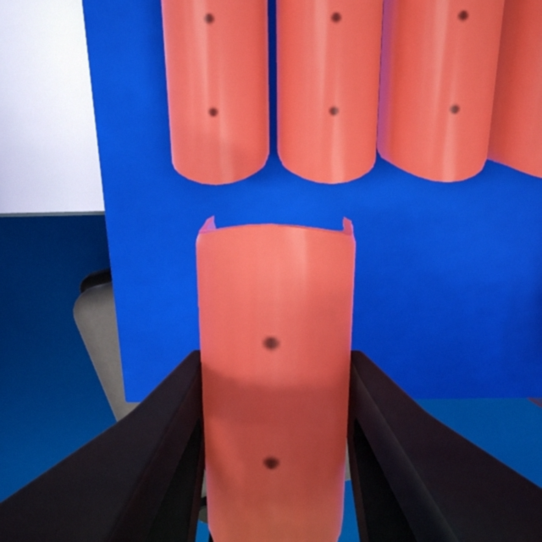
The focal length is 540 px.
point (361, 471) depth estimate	10.5 cm
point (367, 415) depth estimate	9.5 cm
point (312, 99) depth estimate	16.0 cm
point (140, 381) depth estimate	22.4 cm
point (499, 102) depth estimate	17.6 cm
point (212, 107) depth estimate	15.9 cm
